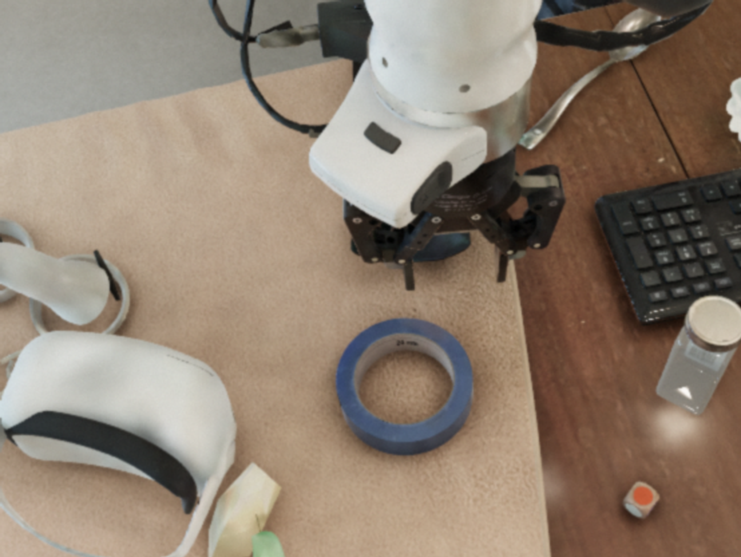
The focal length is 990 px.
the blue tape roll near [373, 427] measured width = 11 cm
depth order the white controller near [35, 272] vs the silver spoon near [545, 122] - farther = the silver spoon
